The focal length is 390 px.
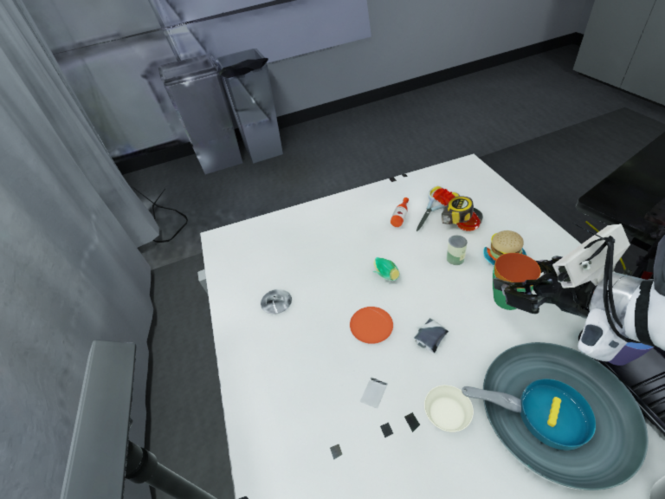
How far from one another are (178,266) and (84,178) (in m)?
0.692

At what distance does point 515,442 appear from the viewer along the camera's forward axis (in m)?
0.659

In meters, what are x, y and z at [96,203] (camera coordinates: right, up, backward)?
(-0.999, 0.196, -1.654)

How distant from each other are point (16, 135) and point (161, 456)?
3.928 ft

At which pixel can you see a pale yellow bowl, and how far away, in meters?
[452, 408], 0.715 meters

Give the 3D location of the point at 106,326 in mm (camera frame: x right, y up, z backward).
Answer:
(-814, -275, -1405)

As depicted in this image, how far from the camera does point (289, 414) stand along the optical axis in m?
0.742

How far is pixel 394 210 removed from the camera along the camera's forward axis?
1132 millimetres

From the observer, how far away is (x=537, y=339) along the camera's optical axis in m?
0.798

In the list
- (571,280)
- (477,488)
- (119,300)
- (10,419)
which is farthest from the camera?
(119,300)

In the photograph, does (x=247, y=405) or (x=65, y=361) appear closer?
(x=247, y=405)

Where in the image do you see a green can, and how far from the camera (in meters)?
(455, 253), 0.932 meters

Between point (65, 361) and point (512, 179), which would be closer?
point (65, 361)

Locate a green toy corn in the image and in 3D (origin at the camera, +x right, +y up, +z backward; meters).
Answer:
(385, 266), at (0.126, -0.040, -0.924)

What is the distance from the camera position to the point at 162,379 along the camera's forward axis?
5.523 ft

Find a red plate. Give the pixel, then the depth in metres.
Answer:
[379,329], 0.847 metres

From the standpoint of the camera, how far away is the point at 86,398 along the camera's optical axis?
1.157ft

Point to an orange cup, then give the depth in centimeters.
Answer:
(514, 265), 75.8 centimeters

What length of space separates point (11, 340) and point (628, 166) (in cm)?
162.9

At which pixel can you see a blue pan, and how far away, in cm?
[574, 430], 66.2 cm

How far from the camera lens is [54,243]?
1259 millimetres

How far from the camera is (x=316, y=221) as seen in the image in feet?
3.718

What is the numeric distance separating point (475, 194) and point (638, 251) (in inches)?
52.10
